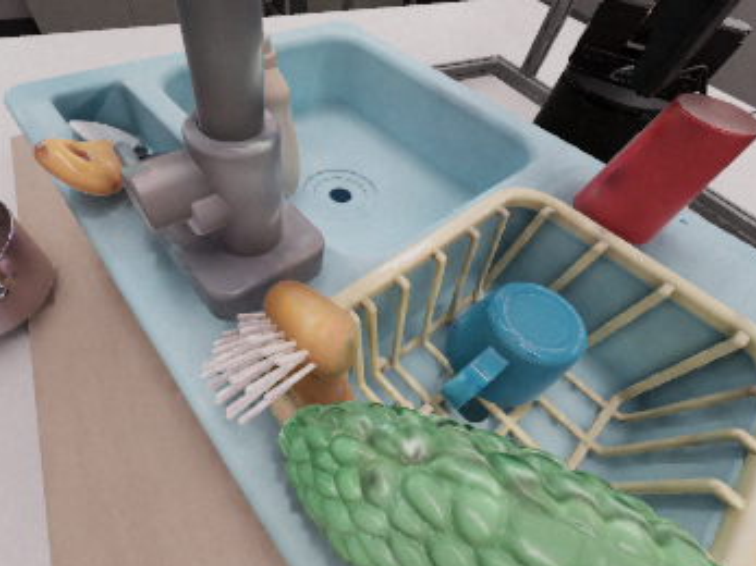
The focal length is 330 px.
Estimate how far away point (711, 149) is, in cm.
13.0
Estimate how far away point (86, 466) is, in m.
0.192
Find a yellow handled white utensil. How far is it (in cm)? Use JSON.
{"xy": [83, 173], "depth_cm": 13.0}
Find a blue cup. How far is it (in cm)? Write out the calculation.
Position in the image: (541, 331)
Edges: (451, 406), (561, 296)
Size in pixels = √((561 - 451)² + (406 - 296)²) = 156 px
Actual size ≈ 7.5 cm
Depth = focal length × actual size / size in pixels = 330 × 7.5 / 156 = 15.9 cm
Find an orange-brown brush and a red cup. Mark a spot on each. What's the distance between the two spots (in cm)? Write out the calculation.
Orange-brown brush: at (308, 347), depth ≈ 8.4 cm
Red cup: at (676, 162), depth ≈ 13.7 cm
Offset in the image plane ≈ 16.4 cm
Depth offset = 13.7 - 8.4 = 5.3 cm
Straight-line distance = √(offset in the image plane² + depth offset²) = √(16.4² + 5.3²) = 17.2 cm
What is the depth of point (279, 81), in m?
0.195
